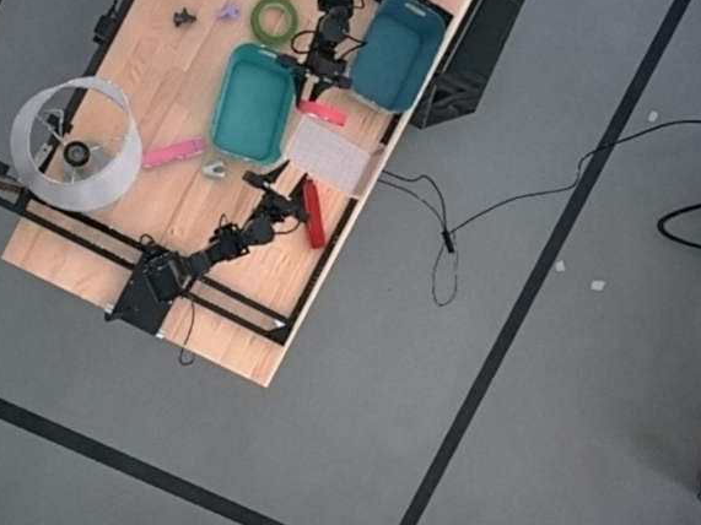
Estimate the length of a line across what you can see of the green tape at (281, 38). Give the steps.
Real span ≈ 12.4 cm
Edge pixels: (257, 37), (291, 3)
Span in pixels = √((291 - 257)² + (37 - 3)²) = 48 px
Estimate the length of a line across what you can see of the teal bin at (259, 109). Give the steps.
Real span ≈ 28.6 cm
Edge pixels: (242, 159), (270, 48)
Span in pixels = √((270 - 242)² + (159 - 48)²) = 114 px
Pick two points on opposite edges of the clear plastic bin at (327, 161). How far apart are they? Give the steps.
Real span ≈ 24.8 cm
Edge pixels: (293, 129), (378, 177)
Span in pixels = √((378 - 293)² + (177 - 129)²) = 98 px
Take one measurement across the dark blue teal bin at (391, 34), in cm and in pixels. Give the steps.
Real span ≈ 28.4 cm
Edge pixels: (371, 107), (420, 3)
Span in pixels = √((420 - 371)² + (107 - 3)²) = 115 px
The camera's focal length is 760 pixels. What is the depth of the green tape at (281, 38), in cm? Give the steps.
Depth = focal length · real span / span in pixels = 760 · 12.4 / 48 = 196.3 cm
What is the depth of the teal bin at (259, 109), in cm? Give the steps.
Depth = focal length · real span / span in pixels = 760 · 28.6 / 114 = 190.7 cm
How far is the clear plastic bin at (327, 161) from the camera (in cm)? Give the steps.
Depth = focal length · real span / span in pixels = 760 · 24.8 / 98 = 192.3 cm
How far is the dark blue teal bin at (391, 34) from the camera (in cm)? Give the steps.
Depth = focal length · real span / span in pixels = 760 · 28.4 / 115 = 187.7 cm
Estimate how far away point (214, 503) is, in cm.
290.0
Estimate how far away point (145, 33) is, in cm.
188.5
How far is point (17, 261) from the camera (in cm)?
186.9
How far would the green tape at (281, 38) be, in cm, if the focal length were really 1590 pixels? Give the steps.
Depth = focal length · real span / span in pixels = 1590 · 12.4 / 48 = 410.8 cm
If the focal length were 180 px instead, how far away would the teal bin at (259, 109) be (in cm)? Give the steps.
Depth = focal length · real span / span in pixels = 180 · 28.6 / 114 = 45.2 cm
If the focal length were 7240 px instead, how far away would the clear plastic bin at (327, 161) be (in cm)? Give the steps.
Depth = focal length · real span / span in pixels = 7240 · 24.8 / 98 = 1832.2 cm
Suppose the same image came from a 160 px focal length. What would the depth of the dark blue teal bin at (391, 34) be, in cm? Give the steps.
Depth = focal length · real span / span in pixels = 160 · 28.4 / 115 = 39.5 cm
